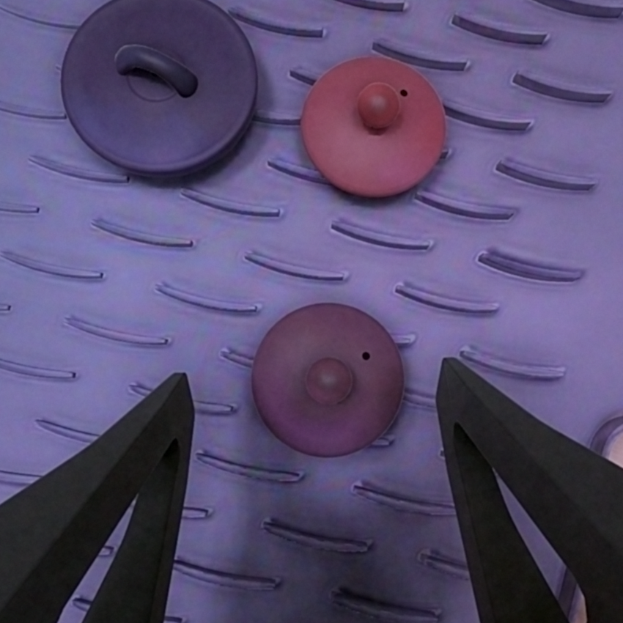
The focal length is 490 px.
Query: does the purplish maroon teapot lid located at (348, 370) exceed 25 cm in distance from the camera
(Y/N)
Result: N.
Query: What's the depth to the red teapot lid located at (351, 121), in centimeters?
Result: 14.8 cm.
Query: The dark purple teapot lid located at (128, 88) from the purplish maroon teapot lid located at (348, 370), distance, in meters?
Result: 0.106 m.
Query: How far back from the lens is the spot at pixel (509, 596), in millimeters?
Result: 88 mm.
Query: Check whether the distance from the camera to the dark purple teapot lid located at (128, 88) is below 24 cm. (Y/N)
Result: Y.
